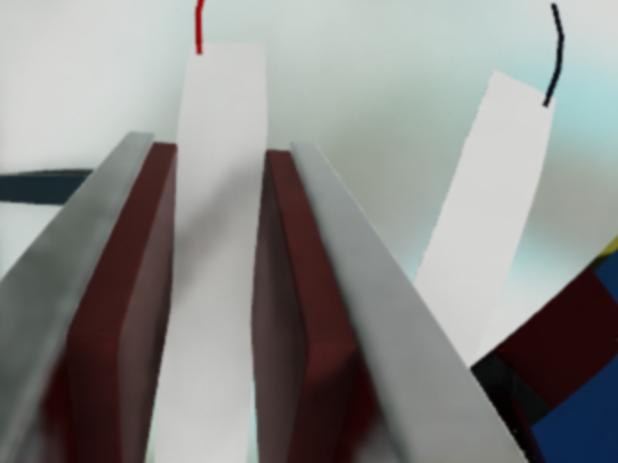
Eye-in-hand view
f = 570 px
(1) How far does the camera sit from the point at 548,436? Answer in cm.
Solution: Around 136.7 cm
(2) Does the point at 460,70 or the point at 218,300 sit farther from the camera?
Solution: The point at 460,70
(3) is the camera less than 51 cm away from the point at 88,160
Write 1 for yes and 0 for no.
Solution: 1
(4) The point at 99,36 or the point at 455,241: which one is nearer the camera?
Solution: The point at 455,241
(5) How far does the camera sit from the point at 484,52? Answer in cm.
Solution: Around 20.7 cm
